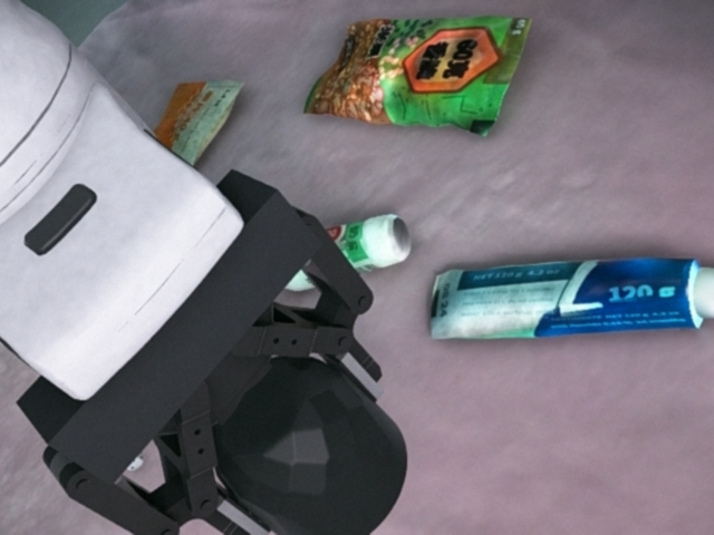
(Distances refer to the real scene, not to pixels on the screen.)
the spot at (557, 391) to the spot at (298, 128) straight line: 0.389m
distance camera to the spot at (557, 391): 0.481m
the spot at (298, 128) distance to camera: 0.775m
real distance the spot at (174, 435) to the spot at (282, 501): 0.052m
